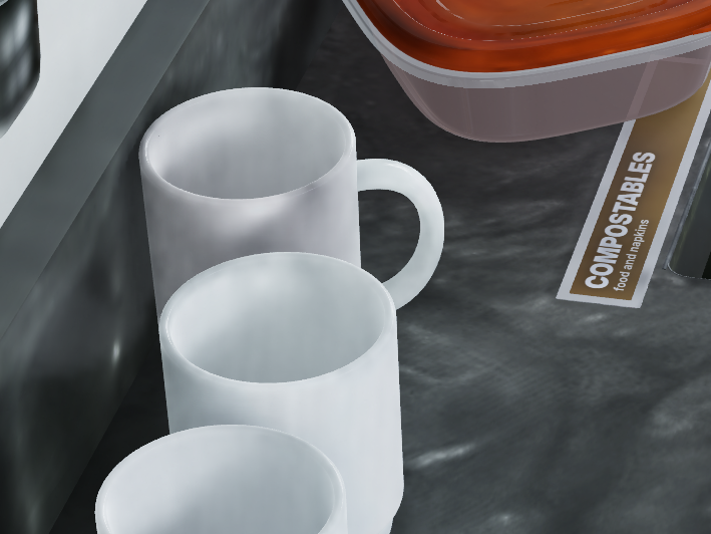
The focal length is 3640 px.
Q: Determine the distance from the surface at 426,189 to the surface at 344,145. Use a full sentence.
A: The straight-line distance between the surface at 426,189 and the surface at 344,145 is 0.1 feet.
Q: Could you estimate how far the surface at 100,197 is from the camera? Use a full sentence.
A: From the look of it, the surface at 100,197 is 4.2 feet from the camera.
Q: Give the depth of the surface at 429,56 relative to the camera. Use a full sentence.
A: The distance from the camera to the surface at 429,56 is 4.7 feet.
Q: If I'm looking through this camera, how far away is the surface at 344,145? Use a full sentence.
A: Seen from the camera, the surface at 344,145 lies at a depth of 4.3 feet.
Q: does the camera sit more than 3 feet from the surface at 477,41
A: yes
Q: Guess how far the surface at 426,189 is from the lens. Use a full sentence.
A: The surface at 426,189 lies at roughly 4.3 feet from the camera.
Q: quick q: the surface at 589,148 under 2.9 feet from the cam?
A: no
